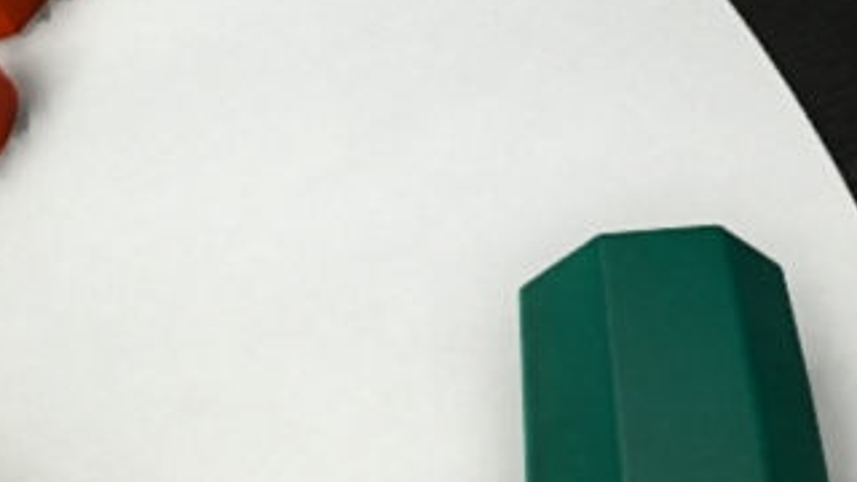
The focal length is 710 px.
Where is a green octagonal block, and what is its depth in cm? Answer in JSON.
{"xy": [633, 349], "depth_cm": 7.8}
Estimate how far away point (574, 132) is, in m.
0.147
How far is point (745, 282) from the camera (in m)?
0.084
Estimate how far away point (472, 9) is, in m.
0.173
